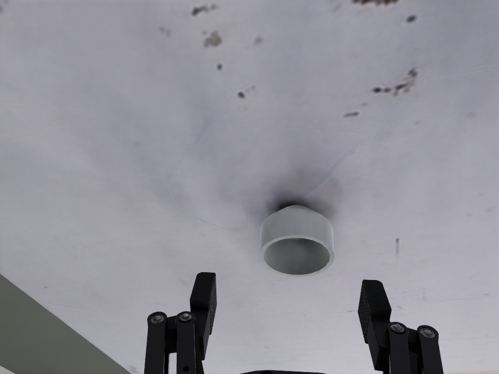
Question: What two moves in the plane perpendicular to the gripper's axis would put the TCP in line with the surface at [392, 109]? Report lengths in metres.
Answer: Right 0.035 metres / up 0.079 metres

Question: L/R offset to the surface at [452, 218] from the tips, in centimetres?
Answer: Right 7.6 centimetres

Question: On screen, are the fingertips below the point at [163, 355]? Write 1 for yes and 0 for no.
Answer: 0

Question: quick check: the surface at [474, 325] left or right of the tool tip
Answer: Right

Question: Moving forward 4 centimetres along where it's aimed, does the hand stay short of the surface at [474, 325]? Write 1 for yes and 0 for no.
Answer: 1

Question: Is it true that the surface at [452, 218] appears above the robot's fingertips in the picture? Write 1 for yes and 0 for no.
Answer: 1

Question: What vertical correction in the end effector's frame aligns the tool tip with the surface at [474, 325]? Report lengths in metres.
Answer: Down 0.078 metres

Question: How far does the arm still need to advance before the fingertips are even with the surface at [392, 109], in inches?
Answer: 0.5 inches

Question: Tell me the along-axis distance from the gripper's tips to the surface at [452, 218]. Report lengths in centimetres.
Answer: 3.4 centimetres

